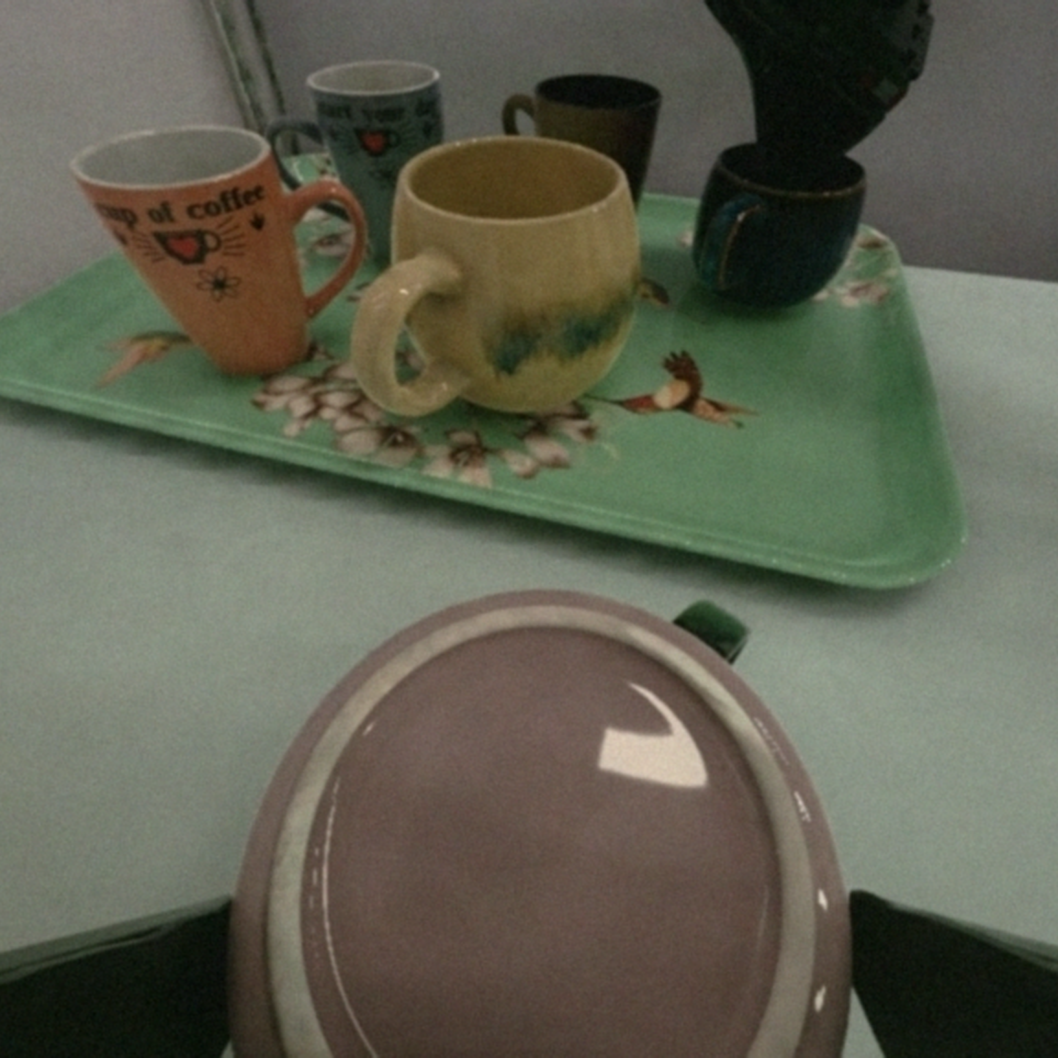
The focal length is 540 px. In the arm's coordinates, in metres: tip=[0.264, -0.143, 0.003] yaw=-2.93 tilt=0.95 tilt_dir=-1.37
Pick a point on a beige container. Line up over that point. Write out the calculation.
Beige container: at (548, 248)
Going straight down, the gripper lands at: (550, 916)
Offset right in the picture ≈ -0.004 m
Offset up in the picture ≈ 0.178 m
Picture right, in the arm's axes = (cos(yaw), sin(yaw)) = (cos(-2.93), sin(-2.93)) = (-0.978, -0.210)
Picture up, in the arm's axes = (-sin(yaw), cos(yaw)) = (0.210, -0.978)
Move = offset right * picture right + offset up * picture up = -0.004 * (-0.978, -0.210) + 0.178 * (0.210, -0.978) = (0.041, -0.173) m
Target = tip + move = (0.264, -0.143) + (0.041, -0.173) = (0.305, -0.316) m
Distance to move = sqrt(0.041^2 + (-0.173)^2) = 0.178 m
Lined up before the move (within 0.02 m)? 0.178 >= 0.02, so no
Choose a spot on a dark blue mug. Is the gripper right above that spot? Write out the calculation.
Dark blue mug: at (768, 269)
Going straight down, the gripper lands at: (550, 916)
Offset right in the picture ≈ 0.111 m
Offset up in the picture ≈ 0.275 m
Picture right, in the arm's axes = (cos(yaw), sin(yaw)) = (cos(-2.93), sin(-2.93)) = (-0.978, -0.210)
Picture up, in the arm's axes = (-sin(yaw), cos(yaw)) = (0.210, -0.978)
Move = offset right * picture right + offset up * picture up = 0.111 * (-0.978, -0.210) + 0.275 * (0.210, -0.978) = (-0.051, -0.292) m
Target = tip + move = (0.264, -0.143) + (-0.051, -0.292) = (0.213, -0.435) m
Distance to move = sqrt((-0.051)^2 + (-0.292)^2) = 0.296 m
Lined up (within 0.02 m)? 0.296 >= 0.02, so no
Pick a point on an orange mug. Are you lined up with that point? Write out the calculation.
Orange mug: at (223, 225)
Going straight down, the gripper lands at: (550, 916)
Offset right in the picture ≈ -0.128 m
Offset up in the picture ≈ 0.212 m
Picture right, in the arm's axes = (cos(yaw), sin(yaw)) = (cos(-2.93), sin(-2.93)) = (-0.978, -0.210)
Picture up, in the arm's axes = (-sin(yaw), cos(yaw)) = (0.210, -0.978)
Move = offset right * picture right + offset up * picture up = -0.128 * (-0.978, -0.210) + 0.212 * (0.210, -0.978) = (0.170, -0.180) m
Target = tip + move = (0.264, -0.143) + (0.170, -0.180) = (0.434, -0.323) m
Distance to move = sqrt(0.170^2 + (-0.180)^2) = 0.248 m
Lined up (within 0.02 m)? 0.248 >= 0.02, so no
